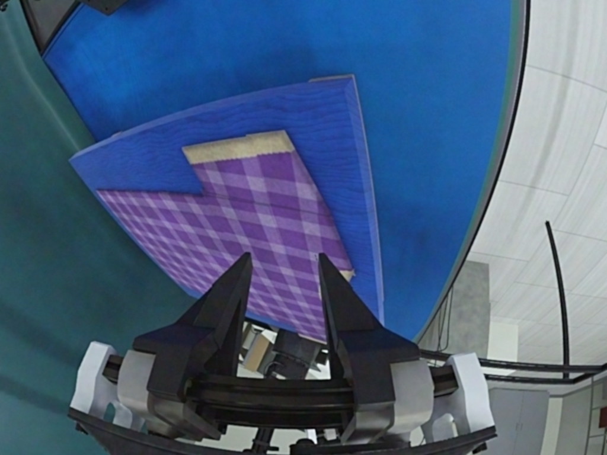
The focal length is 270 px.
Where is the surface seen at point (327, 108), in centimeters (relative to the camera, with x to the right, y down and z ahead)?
(1.3, -6.3, 13.4)

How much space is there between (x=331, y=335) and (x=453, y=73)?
0.672ft

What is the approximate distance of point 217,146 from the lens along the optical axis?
0.180 m

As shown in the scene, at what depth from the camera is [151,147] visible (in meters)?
0.217

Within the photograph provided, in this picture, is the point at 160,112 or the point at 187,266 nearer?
the point at 160,112

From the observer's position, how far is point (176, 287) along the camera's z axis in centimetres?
78.9

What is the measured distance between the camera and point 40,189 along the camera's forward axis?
364 millimetres

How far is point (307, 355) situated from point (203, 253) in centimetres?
48.4

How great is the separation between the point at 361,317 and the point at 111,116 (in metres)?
0.490

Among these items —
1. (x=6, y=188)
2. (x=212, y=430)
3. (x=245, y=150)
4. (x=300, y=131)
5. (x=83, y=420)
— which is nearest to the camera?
(x=83, y=420)

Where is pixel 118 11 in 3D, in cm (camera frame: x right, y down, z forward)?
(-21.9, -25.6, 19.2)

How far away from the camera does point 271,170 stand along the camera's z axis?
0.589ft

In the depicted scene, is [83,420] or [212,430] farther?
[212,430]

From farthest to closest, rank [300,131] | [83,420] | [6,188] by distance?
[6,188], [300,131], [83,420]

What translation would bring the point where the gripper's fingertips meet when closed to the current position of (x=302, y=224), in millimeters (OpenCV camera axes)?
(10, -23, 61)

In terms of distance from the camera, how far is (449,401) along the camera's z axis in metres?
0.075

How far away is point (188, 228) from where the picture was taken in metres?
0.305

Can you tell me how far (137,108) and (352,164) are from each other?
13.77 inches

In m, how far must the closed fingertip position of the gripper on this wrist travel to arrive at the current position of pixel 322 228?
0.065

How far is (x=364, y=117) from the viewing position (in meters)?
0.227

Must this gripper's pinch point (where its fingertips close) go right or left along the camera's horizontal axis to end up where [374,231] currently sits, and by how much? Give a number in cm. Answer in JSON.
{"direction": "right", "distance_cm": 6.7}

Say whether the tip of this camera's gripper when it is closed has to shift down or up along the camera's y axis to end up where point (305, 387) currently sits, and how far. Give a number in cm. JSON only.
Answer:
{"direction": "down", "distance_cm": 3.1}

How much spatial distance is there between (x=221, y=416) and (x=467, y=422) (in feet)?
0.308

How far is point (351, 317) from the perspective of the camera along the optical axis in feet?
0.335

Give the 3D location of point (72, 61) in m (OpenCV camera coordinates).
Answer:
(-0.392, -0.280, 0.273)

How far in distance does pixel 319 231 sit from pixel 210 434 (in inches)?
6.33

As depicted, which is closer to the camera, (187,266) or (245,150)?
(245,150)
